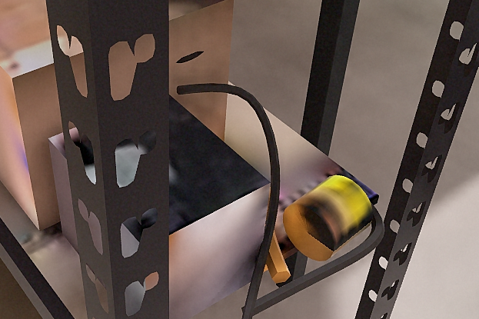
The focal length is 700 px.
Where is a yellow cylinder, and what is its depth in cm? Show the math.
Position in the image: (352, 210)
Opposite edges: (293, 244), (362, 190)
Apparent span = sqrt((362 - 293)^2 + (244 - 190)^2) = 88 px
True span ≈ 6.8 cm
Distance from the camera = focal length * true span / apparent span = 700 * 6.8 / 88 = 54.1 cm
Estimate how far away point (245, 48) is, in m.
1.617
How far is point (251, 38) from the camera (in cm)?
164.6
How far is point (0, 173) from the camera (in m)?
0.598
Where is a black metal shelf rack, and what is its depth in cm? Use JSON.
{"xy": [131, 14], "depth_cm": 27.0}
